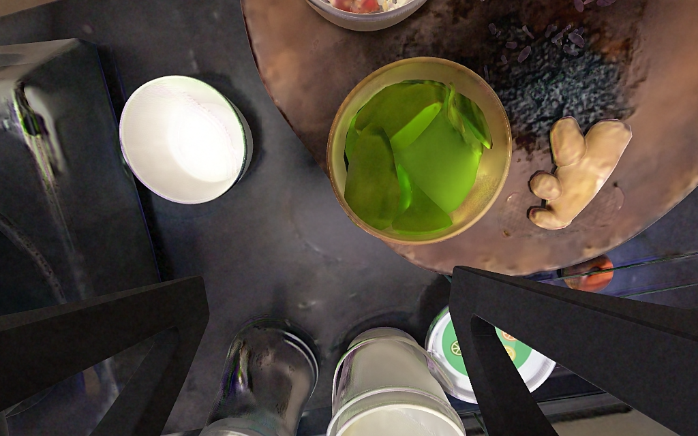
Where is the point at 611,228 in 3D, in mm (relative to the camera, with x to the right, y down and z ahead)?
(225, 9, 254)

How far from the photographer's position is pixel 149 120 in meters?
0.279

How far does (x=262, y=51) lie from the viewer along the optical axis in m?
0.223

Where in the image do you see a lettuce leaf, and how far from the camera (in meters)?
[379, 177], 0.192 meters

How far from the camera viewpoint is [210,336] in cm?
38.3

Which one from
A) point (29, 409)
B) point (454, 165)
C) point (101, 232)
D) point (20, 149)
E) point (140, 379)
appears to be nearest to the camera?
point (140, 379)

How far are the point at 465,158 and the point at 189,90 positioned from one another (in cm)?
25.2

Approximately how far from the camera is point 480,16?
214 mm

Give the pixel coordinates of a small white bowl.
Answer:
(174,116)

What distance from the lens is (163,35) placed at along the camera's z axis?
0.291 meters

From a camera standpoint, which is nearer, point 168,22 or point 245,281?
point 168,22

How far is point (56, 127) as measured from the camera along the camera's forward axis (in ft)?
0.765

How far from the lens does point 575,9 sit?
212 millimetres

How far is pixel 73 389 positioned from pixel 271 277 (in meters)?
0.203

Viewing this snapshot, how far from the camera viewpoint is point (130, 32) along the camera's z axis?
29.1 centimetres

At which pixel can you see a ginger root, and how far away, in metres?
(604,151), 0.214 metres

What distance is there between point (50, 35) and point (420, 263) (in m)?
0.422

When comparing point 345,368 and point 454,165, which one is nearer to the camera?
point 454,165

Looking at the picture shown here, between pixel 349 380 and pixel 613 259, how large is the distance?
33.0cm

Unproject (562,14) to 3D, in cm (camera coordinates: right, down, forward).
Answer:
(15.3, -14.6, 21.3)
